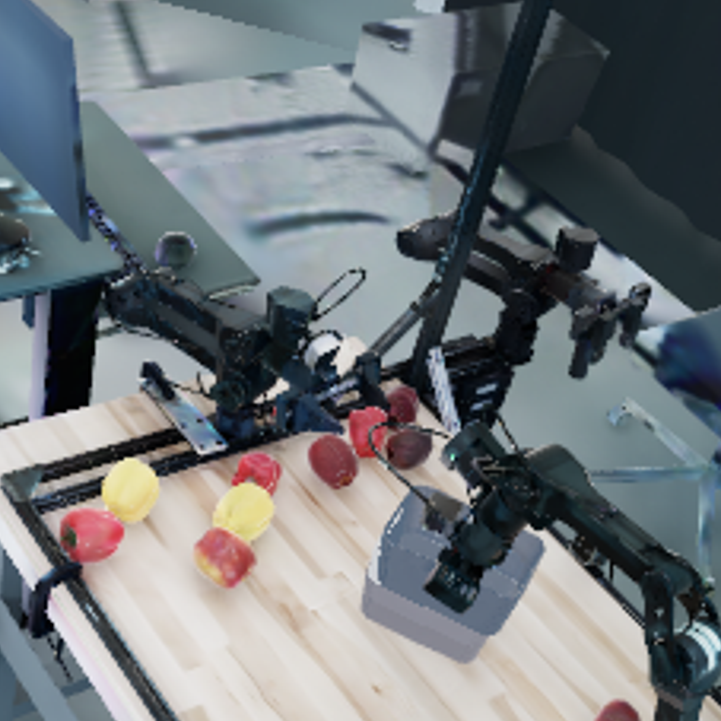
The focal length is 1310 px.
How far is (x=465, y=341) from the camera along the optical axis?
8.049 ft

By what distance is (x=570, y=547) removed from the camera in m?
2.05

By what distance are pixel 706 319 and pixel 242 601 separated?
75.43 inches

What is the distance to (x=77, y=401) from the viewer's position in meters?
2.31

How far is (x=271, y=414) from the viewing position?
2117mm

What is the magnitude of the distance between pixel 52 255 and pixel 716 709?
1233 millimetres

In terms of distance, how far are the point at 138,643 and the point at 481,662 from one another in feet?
1.59

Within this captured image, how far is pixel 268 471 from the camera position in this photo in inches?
77.22

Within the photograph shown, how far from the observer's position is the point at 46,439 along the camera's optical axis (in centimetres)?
199.4

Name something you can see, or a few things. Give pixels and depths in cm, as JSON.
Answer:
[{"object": "red yellow fruit", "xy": [214, 557], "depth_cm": 179.7}]

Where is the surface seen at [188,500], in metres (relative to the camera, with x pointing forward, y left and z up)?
(1.961, 0.259, -0.211)

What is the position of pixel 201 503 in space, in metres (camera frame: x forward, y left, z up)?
(1.961, 0.239, -0.216)

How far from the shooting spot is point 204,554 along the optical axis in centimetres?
180.3

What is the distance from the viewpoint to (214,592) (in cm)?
182.7
